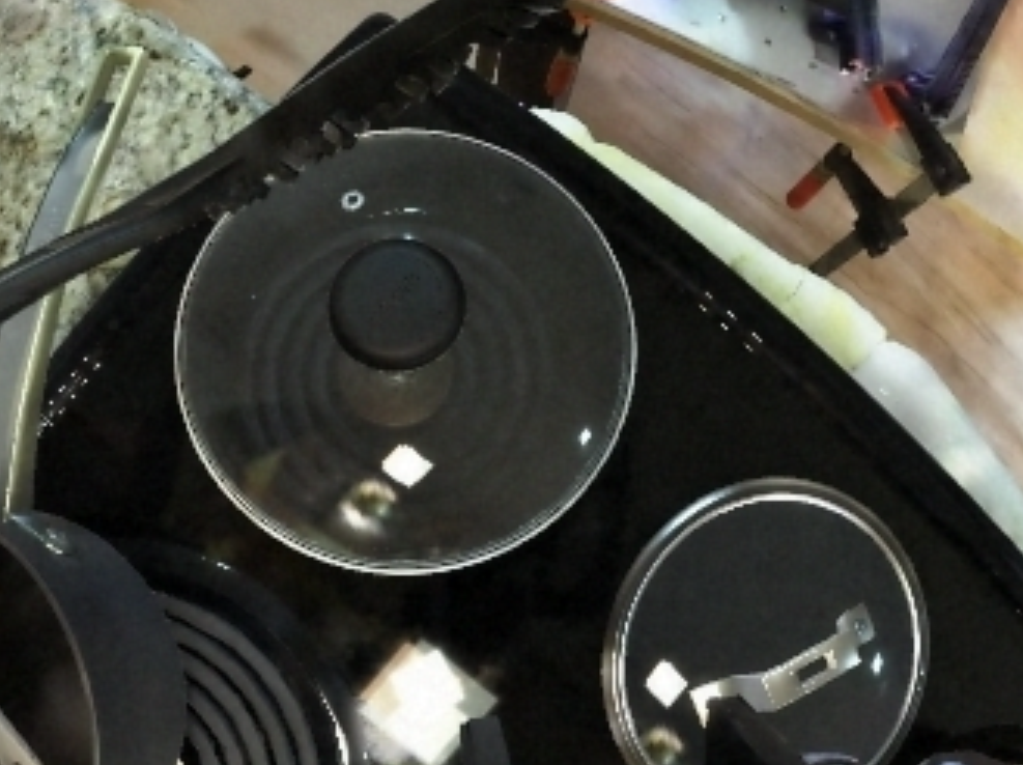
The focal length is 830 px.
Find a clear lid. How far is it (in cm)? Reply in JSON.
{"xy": [424, 440], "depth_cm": 33.7}
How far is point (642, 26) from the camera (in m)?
0.560
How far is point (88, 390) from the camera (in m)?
0.389
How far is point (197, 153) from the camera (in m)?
0.455
